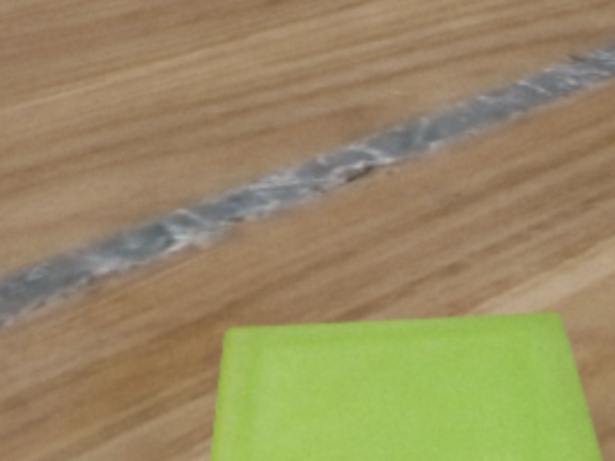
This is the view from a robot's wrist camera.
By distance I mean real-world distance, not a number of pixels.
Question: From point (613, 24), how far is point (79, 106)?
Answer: 7.5 in.

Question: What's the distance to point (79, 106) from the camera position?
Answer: 13.6 in.

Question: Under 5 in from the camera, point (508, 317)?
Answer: No.

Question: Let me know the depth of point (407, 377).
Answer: 6.1 in.

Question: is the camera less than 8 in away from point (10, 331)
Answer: No.

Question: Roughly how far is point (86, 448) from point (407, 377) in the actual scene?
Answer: 3.7 in.

